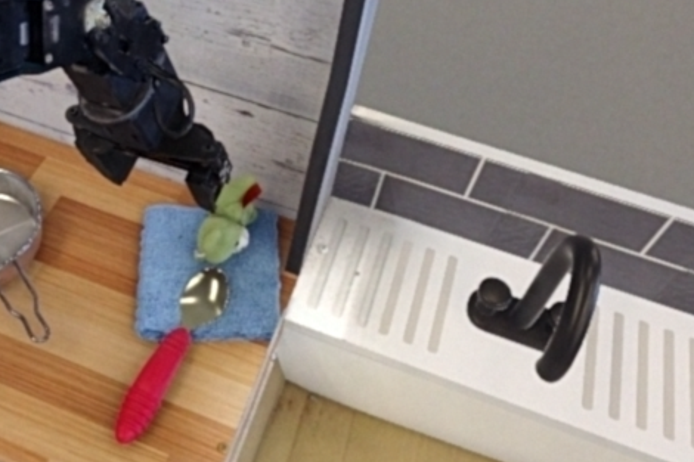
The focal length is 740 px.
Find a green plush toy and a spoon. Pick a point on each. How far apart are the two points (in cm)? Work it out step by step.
Green plush toy: pixel (220, 242), depth ≈ 52.1 cm
Spoon: pixel (214, 287), depth ≈ 53.3 cm
Gap across the image ≈ 3.4 cm
Depth gap = 53.3 - 52.1 = 1.2 cm
Straight-line distance = √(gap across the image² + depth gap²) = √(3.4² + 1.2²) = 3.6 cm
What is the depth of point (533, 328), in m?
0.534
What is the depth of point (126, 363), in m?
0.504
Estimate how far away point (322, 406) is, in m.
0.598
